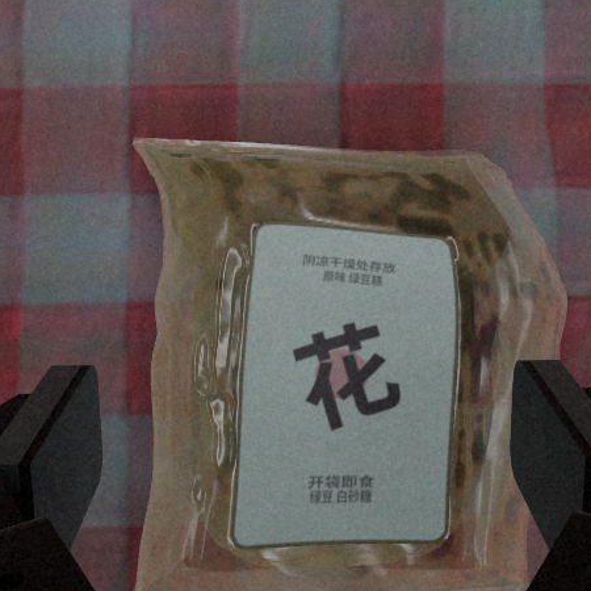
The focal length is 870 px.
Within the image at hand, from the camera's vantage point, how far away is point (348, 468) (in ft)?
0.63

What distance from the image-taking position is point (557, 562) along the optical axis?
85 mm

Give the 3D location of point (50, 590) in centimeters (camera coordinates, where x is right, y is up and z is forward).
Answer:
(-2.2, -2.7, 8.2)

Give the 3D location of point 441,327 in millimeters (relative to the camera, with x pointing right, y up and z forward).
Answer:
(32, -7, 192)

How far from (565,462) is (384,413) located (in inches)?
2.73

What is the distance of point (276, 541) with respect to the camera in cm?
19.1

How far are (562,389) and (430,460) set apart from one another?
60 millimetres

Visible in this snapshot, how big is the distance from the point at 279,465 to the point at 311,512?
0.040 ft

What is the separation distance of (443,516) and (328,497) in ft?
0.08

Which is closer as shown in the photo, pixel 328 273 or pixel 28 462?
pixel 28 462

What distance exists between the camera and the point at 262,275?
0.630ft

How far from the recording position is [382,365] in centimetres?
19.2

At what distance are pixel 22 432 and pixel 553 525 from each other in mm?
78

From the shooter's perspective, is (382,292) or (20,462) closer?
(20,462)

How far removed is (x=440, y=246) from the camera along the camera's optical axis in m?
0.19

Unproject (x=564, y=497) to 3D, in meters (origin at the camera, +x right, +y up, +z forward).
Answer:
(0.038, -0.028, 0.126)

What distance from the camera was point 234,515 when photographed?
19.1cm

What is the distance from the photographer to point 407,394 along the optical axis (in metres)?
0.19

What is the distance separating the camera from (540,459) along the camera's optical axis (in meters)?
0.14
